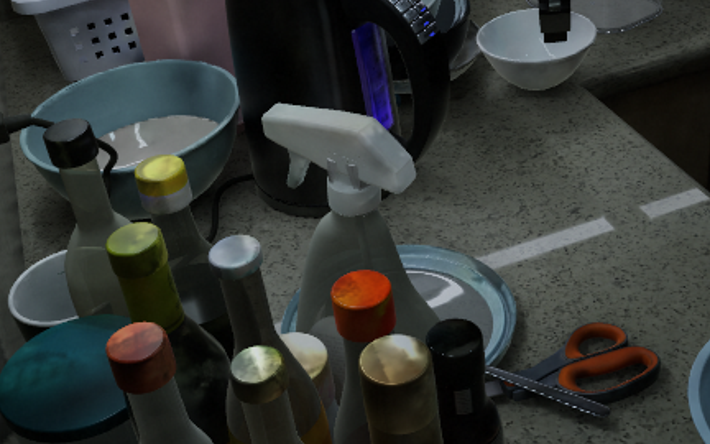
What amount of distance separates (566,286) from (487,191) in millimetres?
159

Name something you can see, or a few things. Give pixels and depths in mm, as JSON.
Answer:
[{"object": "white bowl", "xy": [554, 63], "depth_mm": 1065}, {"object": "orange handled scissors", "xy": [567, 359], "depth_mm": 777}]

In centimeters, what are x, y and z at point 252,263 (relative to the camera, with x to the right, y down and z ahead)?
(-5.1, 2.1, 51.4)

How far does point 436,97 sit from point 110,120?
0.390 meters

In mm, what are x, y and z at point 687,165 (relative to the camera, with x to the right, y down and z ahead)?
(409, -70, 1280)

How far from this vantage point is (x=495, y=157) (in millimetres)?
1037

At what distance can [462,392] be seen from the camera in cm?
60.3

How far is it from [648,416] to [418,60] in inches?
13.48

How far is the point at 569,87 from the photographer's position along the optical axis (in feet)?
3.703

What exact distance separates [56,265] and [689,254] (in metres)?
0.520

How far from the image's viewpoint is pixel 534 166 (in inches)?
39.90

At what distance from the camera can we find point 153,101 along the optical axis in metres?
1.109

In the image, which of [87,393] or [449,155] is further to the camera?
[449,155]

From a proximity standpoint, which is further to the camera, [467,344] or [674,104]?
[674,104]

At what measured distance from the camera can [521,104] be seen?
1.114 metres

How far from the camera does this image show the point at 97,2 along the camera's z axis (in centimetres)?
125.1

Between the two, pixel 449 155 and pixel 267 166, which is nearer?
pixel 267 166

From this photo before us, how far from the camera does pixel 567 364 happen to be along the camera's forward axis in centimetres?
77.3
